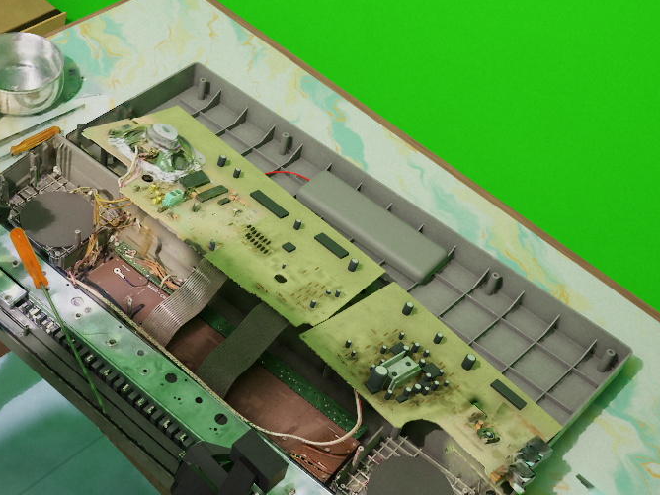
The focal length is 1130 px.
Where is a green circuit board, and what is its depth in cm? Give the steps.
Pixel: (378, 361)
Edges: (343, 310), (535, 476)
Size in pixels = √((535 − 343)² + (476 − 310)²) = 254 px
Actual size ≈ 26.4 cm
Depth = focal length × actual size ÷ size in pixels = 1130 × 26.4 ÷ 254 = 117.4 cm
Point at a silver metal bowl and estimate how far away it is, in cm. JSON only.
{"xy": [21, 63], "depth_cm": 161.5}
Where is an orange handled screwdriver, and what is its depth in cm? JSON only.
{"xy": [34, 262], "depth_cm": 130.5}
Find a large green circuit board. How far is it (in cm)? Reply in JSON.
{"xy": [293, 242], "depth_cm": 134.9}
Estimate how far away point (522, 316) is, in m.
1.367
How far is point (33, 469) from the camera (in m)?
2.094
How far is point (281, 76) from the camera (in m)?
1.660
